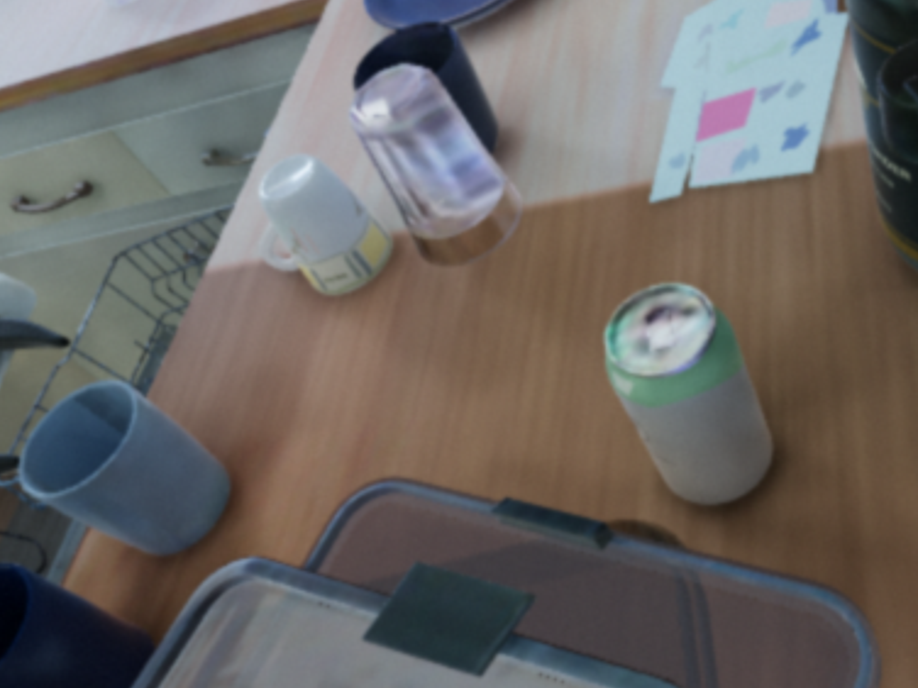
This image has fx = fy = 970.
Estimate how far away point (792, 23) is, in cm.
73.2
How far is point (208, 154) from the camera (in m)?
1.248
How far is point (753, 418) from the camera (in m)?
0.482
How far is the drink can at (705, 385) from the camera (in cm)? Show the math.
Physical size ≈ 6.1 cm
Opposite edges: (632, 422), (745, 366)
Size in the image = √((745 - 632)² + (422 - 366)²) = 126 px
Depth = focal length · physical size / size in the image = 970 · 6.1 / 126 = 47.0 cm
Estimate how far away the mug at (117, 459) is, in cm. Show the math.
Physical size ≈ 12.4 cm
Opposite edges: (41, 419), (219, 514)
Size in the image = √((219 - 41)² + (514 - 419)²) = 202 px
Depth = focal length · physical size / size in the image = 970 · 12.4 / 202 = 59.5 cm
